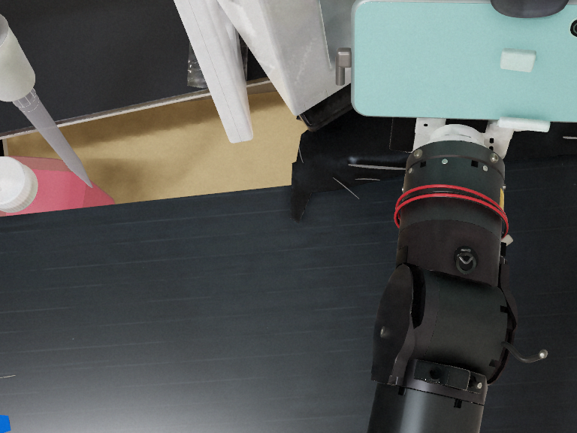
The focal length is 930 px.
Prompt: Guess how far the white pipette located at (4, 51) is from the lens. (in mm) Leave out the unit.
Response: 591

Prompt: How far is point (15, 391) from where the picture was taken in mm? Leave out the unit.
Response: 720

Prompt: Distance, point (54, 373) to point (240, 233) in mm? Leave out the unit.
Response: 181

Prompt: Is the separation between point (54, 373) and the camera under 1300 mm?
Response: Yes

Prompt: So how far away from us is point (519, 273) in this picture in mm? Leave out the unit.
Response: 693

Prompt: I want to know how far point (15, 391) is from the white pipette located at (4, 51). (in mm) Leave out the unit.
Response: 275

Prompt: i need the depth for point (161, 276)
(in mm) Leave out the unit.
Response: 726

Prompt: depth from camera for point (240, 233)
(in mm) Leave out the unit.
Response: 726

